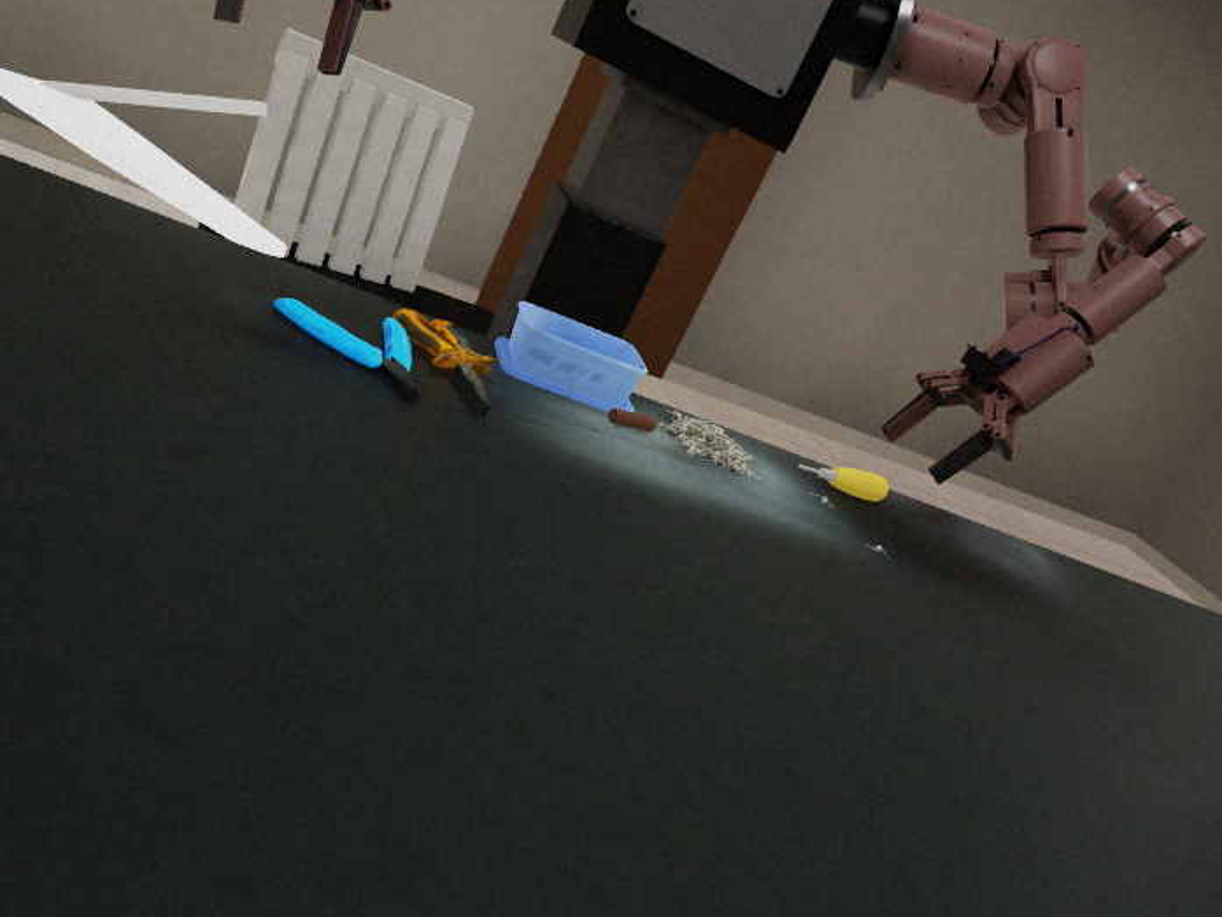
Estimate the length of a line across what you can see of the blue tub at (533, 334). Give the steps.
Physical span ≈ 11.0 cm
Edge pixels: (512, 331), (638, 380)
Apparent span = √((638 − 512)² + (380 − 331)²) = 135 px
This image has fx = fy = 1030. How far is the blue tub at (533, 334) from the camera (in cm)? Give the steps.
Depth = focal length × physical span ÷ apparent span = 1030 × 11.0 ÷ 135 = 83.9 cm
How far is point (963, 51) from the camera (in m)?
1.28
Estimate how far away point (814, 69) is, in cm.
124.1
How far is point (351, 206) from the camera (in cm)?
207.1
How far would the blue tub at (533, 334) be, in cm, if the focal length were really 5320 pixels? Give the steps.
Depth = focal length × physical span ÷ apparent span = 5320 × 11.0 ÷ 135 = 433.5 cm
